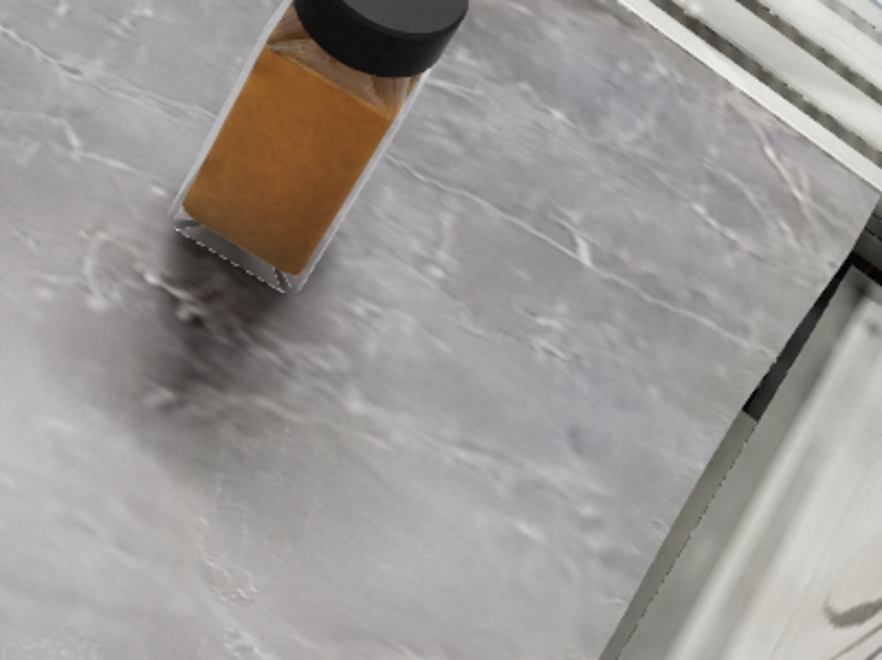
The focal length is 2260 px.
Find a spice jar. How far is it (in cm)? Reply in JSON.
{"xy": [293, 111], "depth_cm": 59.6}
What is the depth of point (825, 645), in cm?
62.9
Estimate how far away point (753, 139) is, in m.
0.771
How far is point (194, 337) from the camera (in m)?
0.622
